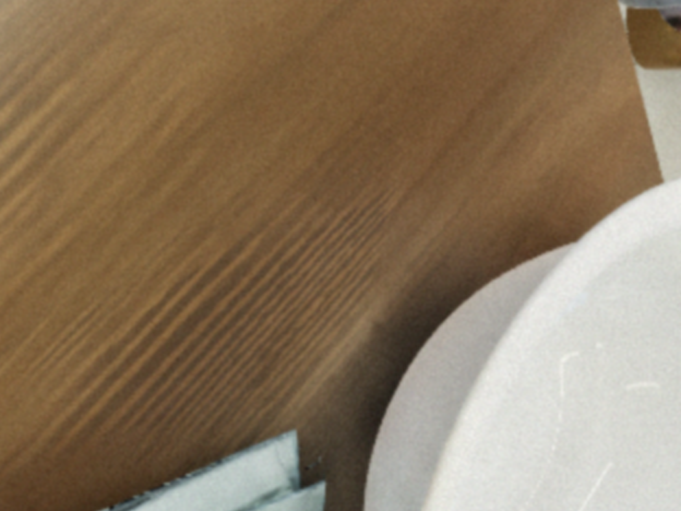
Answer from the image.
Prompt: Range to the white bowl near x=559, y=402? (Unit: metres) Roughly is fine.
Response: 0.27 m.

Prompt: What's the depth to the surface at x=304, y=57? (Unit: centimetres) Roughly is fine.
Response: 18 cm.

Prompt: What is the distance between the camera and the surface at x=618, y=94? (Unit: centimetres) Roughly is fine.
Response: 27 cm.

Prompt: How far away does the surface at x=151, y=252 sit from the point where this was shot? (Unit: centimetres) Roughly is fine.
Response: 16 cm.

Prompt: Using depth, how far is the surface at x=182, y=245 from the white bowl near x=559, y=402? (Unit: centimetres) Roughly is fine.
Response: 19 cm.

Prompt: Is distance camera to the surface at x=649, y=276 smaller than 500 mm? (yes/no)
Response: Yes.

